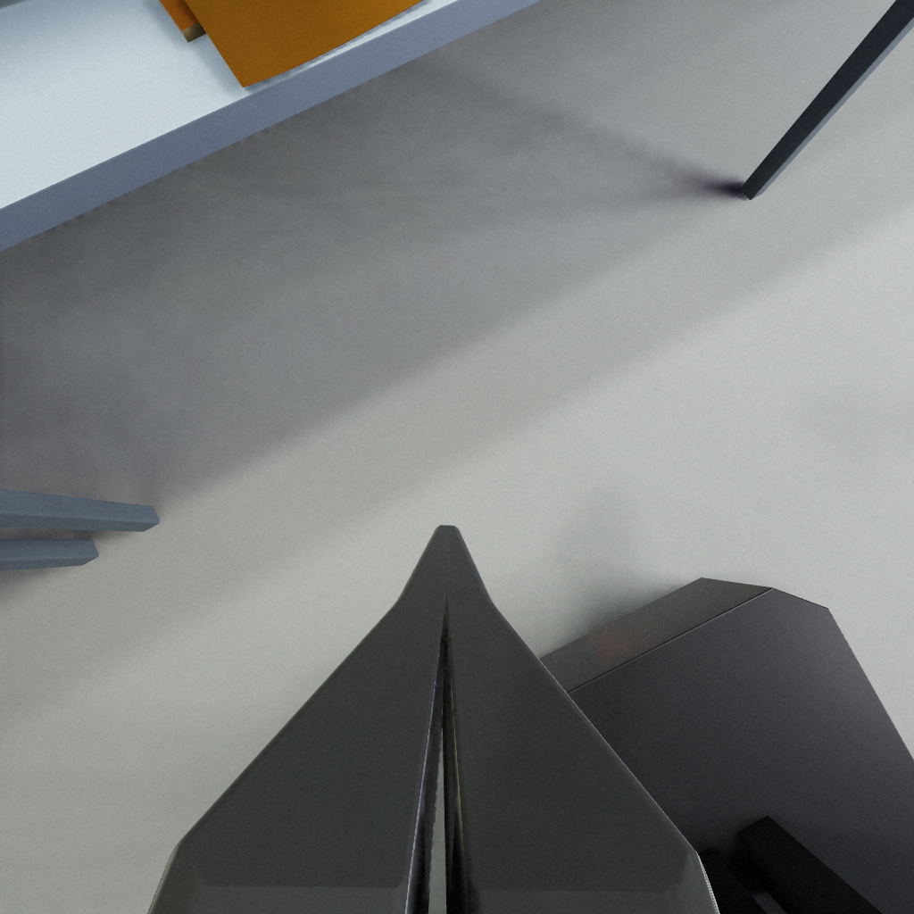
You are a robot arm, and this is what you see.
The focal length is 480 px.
> Estimate how far the point at x=255, y=9 sits to the left or right of the gripper tips.
(1) right: 4 inches
(2) left: 4 inches
2
> gripper has to go left to reach the point at x=273, y=42?
(1) Yes
(2) No
1
> How far ahead of the fingertips, along the gripper's axis, is the point at x=273, y=42?
(1) 2 inches
(2) 6 inches
(3) 3 inches
(4) 11 inches
4
